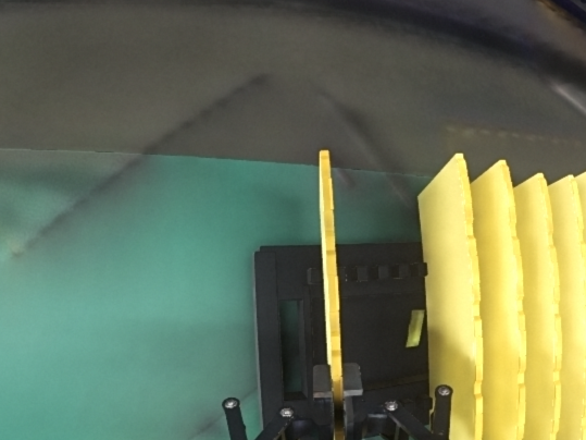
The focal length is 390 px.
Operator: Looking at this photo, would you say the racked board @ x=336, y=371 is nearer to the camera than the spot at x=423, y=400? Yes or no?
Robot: yes
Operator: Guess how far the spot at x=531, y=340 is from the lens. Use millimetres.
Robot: 226 millimetres
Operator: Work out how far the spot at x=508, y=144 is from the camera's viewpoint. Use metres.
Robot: 0.368 metres
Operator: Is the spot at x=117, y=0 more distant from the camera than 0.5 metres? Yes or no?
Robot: no
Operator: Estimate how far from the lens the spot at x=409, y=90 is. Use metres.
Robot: 0.354 metres
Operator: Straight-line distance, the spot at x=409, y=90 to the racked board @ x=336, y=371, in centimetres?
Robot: 29.1 centimetres
